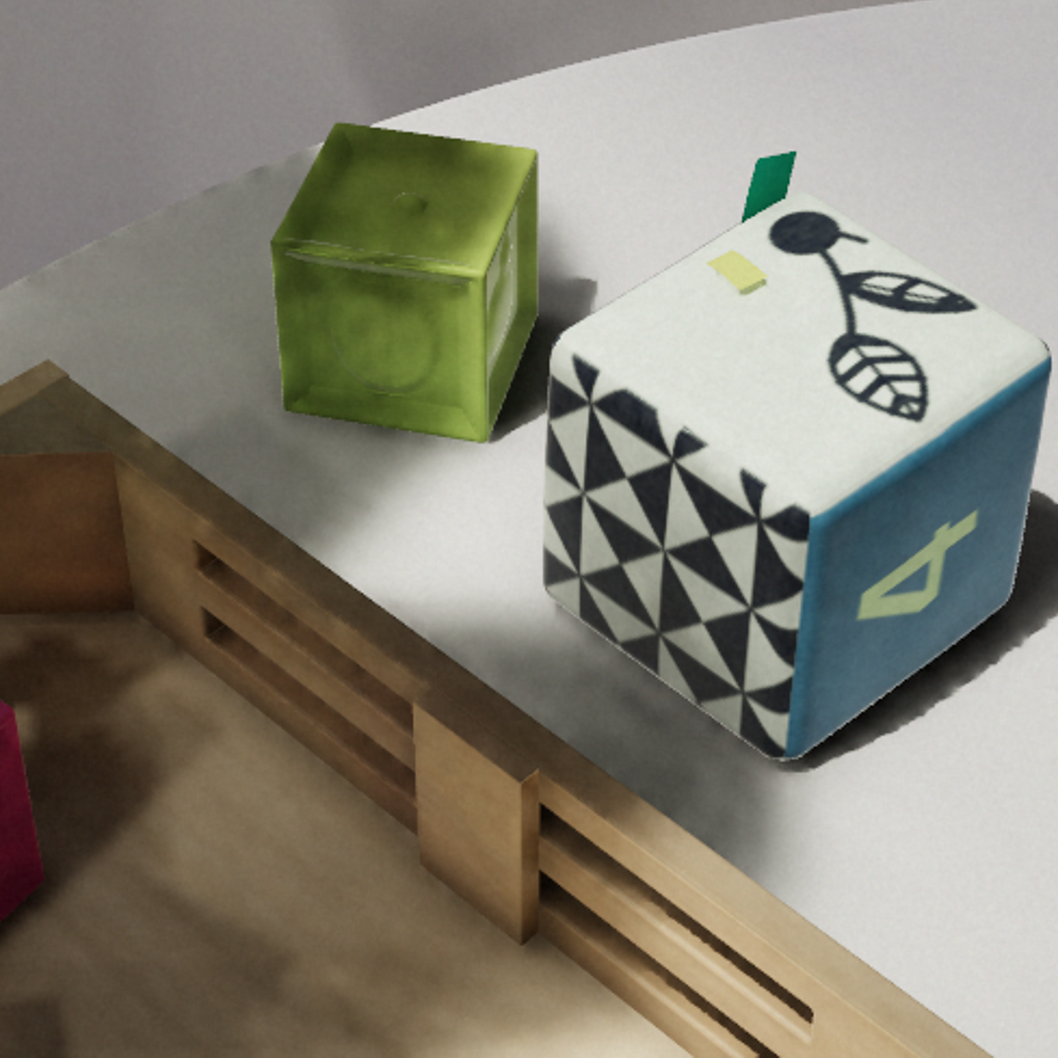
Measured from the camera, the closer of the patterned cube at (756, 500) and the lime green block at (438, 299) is the patterned cube.
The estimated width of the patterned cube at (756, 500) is 0.11 metres.
